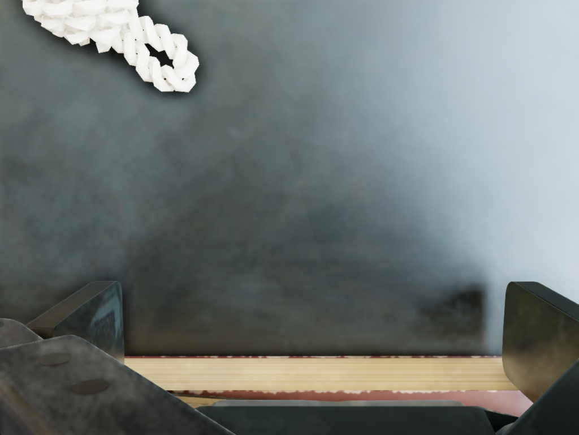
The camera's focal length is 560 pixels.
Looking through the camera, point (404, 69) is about 130 mm away.
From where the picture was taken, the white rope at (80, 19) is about 114 mm away.
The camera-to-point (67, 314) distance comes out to 97 mm.
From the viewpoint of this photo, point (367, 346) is 138 mm away.
